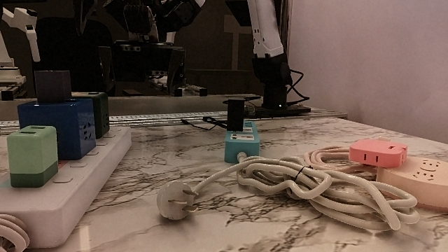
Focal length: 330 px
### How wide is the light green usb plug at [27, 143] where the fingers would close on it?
4.1 cm or so.

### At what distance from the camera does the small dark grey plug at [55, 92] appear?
Around 34.4 cm.

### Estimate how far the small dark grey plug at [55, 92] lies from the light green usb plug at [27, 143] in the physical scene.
My estimate is 9.6 cm.

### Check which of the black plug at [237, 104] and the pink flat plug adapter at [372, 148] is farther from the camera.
The more distant is the black plug.

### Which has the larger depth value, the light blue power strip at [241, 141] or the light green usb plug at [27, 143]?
The light blue power strip is further.

